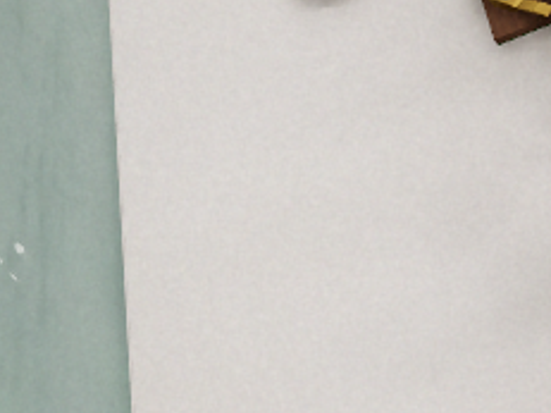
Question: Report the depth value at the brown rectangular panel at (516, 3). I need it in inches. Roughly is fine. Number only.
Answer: 32

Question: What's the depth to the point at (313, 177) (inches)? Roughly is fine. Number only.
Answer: 33

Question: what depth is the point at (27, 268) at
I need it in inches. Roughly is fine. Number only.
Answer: 29

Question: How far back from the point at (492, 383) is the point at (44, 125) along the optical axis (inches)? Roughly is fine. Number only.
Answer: 7

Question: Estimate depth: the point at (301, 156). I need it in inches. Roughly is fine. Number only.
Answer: 33

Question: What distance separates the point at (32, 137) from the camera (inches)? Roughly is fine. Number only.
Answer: 32

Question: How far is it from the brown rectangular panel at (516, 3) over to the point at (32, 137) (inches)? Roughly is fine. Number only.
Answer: 14

